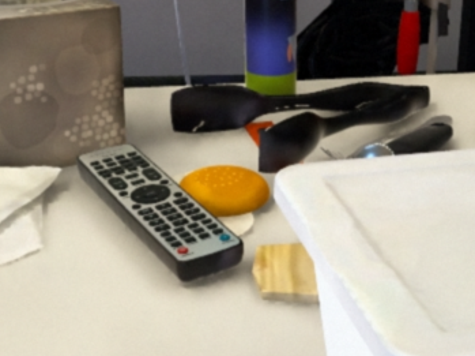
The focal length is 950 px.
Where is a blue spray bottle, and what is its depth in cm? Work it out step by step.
Position in the image: (275, 40)
Edges: (245, 26), (296, 26)
Span in pixels = 296 - 245 = 51 px
Actual span: about 4.9 cm
Depth = focal length * actual span / span in pixels = 950 * 4.9 / 51 = 91.3 cm
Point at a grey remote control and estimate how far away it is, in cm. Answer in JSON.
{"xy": [191, 227], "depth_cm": 66.1}
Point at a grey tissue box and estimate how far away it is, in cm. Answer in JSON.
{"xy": [71, 68], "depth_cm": 77.1}
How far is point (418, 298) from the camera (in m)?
0.39
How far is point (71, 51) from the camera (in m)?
0.77
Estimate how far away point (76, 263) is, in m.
0.66
